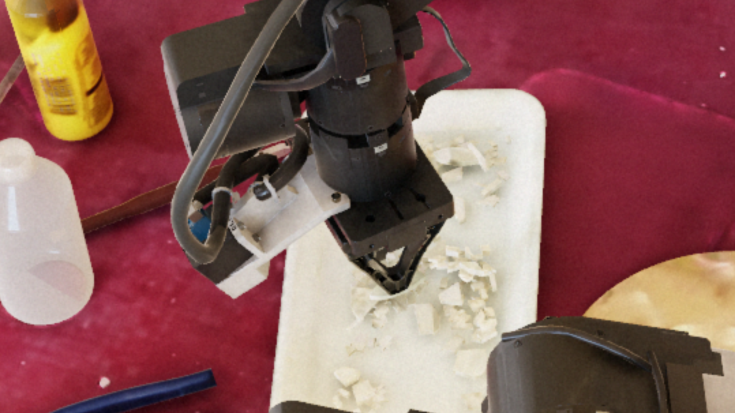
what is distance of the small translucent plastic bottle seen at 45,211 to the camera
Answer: 5.4 feet.
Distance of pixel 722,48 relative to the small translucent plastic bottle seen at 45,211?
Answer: 1.5 feet.
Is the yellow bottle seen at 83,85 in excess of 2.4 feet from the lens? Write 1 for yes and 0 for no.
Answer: 1
